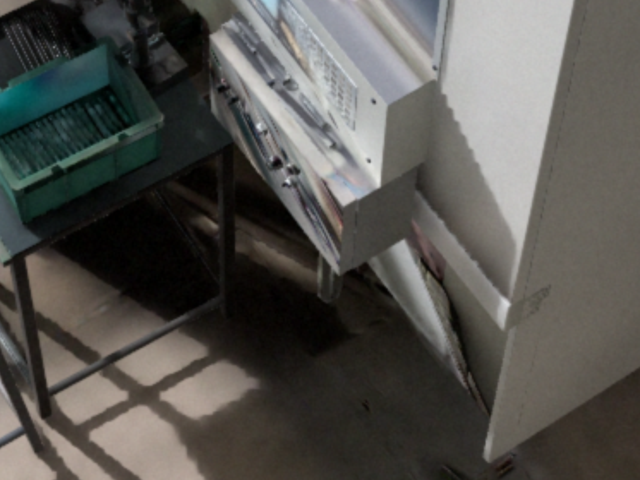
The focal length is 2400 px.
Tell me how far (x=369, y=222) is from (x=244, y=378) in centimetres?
87.8

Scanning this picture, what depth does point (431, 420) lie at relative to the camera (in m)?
4.854

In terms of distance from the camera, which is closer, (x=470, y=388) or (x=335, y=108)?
(x=335, y=108)

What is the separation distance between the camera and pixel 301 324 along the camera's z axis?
495.2 cm

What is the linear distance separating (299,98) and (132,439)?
3.375ft

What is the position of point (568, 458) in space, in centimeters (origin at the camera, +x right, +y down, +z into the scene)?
(50.0, 44.0, 482.1)

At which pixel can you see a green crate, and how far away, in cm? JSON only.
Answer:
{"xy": [78, 180], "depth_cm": 423.8}

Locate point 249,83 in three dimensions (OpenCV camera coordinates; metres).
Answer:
(-0.120, -0.269, 4.114)

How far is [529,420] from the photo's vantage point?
4.612 metres

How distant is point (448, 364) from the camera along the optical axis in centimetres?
475.7

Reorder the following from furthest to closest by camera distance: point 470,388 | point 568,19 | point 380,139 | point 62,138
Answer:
point 470,388 → point 62,138 → point 380,139 → point 568,19

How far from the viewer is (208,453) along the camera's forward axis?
15.772ft

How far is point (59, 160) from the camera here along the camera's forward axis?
430.0cm

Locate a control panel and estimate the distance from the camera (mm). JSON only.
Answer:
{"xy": [361, 81], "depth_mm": 3842}

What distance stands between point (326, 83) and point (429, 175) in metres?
0.248

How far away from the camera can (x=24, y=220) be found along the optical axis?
4249 millimetres

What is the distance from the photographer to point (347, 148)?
405.6cm

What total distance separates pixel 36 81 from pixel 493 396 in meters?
1.085

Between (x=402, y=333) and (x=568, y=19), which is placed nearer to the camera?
(x=568, y=19)
